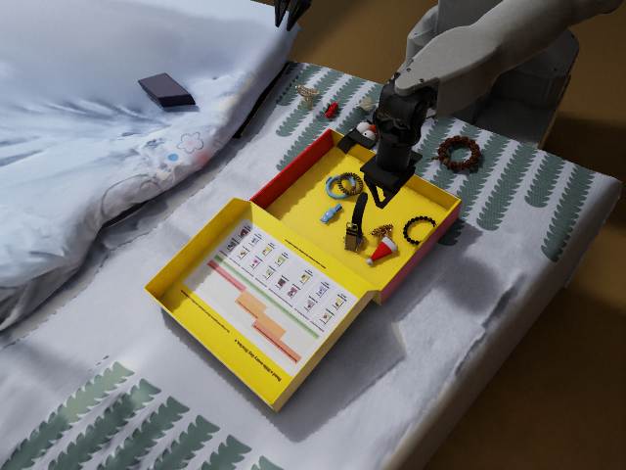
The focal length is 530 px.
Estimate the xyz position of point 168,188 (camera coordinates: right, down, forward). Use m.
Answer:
(-0.321, -0.103, 1.170)

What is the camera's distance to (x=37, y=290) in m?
1.007

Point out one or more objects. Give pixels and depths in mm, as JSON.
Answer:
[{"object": "black strap wristwatch", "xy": [357, 237], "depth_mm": 1060}, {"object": "dark purple block", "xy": [176, 93], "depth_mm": 1233}, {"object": "brown beaded bracelet", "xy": [472, 147], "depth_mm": 1171}, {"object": "yellow box", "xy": [262, 254], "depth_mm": 1017}]

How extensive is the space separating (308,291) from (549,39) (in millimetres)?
583

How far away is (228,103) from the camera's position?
1.247 meters

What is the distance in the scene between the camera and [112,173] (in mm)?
1123

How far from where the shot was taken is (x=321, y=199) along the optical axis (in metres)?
1.138

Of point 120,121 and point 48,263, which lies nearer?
point 48,263

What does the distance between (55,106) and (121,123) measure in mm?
191

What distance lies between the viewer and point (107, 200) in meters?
1.096

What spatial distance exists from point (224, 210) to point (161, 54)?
0.591 m

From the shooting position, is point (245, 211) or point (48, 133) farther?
point (48, 133)

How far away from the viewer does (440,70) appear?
79.0cm

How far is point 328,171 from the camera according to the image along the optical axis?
1.180 m

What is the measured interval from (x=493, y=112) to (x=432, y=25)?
319 millimetres

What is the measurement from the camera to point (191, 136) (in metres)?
1.217

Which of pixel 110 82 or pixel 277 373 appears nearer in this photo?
pixel 277 373

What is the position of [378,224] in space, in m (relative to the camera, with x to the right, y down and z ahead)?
(0.134, -0.021, 1.084)
